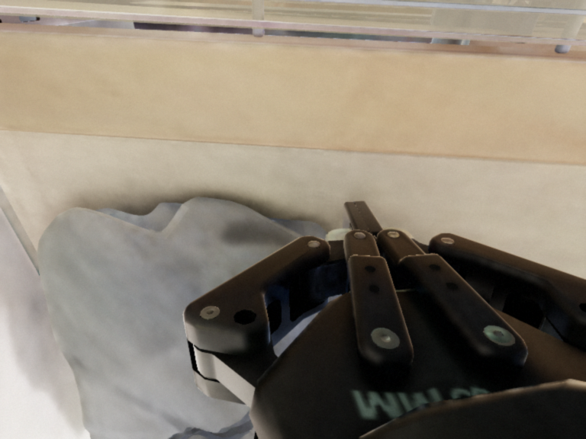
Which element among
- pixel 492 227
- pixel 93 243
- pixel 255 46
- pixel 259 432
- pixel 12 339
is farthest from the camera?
pixel 12 339

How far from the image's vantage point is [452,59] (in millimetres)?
141

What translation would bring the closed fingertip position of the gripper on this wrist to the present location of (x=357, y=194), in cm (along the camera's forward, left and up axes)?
(1.1, -0.4, 1.3)

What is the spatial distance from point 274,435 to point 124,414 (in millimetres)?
183

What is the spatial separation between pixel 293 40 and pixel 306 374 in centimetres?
14.6

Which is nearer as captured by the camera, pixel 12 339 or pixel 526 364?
pixel 526 364

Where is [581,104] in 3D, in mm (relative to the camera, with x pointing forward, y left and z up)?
(148, -130, 52)

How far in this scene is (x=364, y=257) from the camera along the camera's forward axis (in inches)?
4.01

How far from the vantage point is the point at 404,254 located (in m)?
0.112

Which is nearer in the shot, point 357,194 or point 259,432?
point 259,432

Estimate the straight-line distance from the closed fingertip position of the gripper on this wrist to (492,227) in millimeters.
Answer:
86

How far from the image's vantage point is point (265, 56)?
145mm

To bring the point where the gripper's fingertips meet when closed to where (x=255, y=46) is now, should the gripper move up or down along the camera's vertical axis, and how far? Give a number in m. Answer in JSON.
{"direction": "up", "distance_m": 0.075}

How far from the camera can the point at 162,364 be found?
0.565ft

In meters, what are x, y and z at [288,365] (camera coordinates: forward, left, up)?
(0.074, 0.001, -0.033)

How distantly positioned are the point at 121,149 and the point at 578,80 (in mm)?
220

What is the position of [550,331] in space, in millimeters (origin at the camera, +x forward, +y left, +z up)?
(93, -73, -32)

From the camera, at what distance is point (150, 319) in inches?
6.55

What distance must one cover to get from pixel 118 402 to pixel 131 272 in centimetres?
9.3

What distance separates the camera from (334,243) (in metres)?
0.132

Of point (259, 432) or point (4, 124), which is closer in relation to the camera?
point (259, 432)

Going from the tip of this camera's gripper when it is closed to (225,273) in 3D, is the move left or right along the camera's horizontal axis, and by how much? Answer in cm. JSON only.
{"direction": "left", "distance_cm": 6.6}

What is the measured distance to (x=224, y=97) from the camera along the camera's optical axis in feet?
0.513

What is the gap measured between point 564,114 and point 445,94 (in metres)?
0.056

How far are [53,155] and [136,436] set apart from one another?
6.77 inches

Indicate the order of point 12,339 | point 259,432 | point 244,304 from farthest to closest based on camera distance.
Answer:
point 12,339
point 244,304
point 259,432

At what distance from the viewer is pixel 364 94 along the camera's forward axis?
5.97 inches
